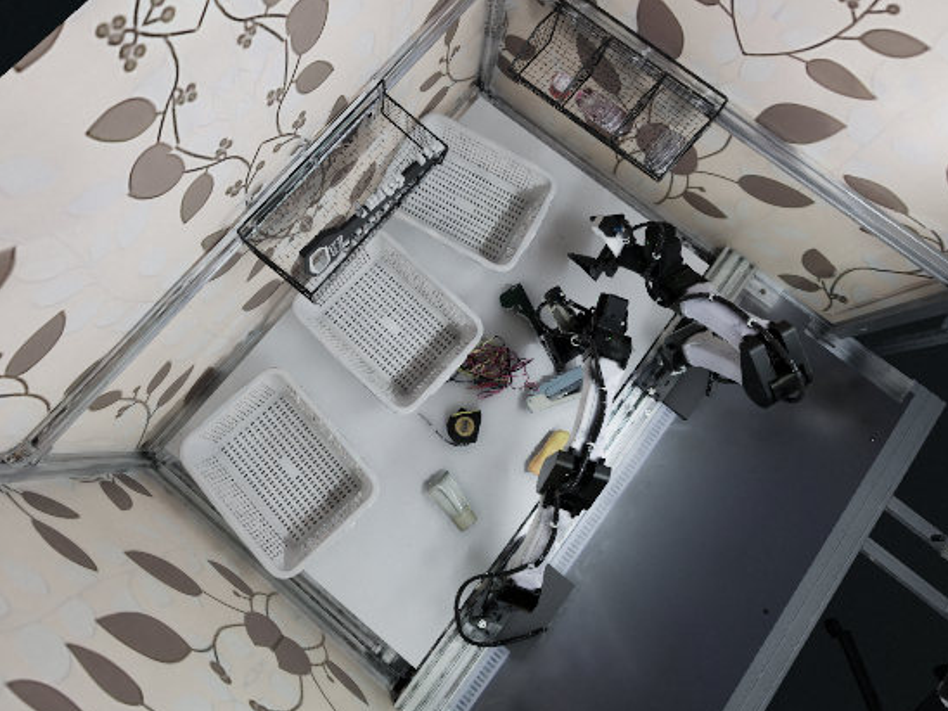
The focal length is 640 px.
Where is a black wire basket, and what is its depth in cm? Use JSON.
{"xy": [441, 156], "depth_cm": 113.4}
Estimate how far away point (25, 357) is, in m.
0.84
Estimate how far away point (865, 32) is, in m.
0.89
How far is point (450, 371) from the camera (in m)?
1.33
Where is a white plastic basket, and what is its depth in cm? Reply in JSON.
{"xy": [540, 199], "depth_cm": 147.5}
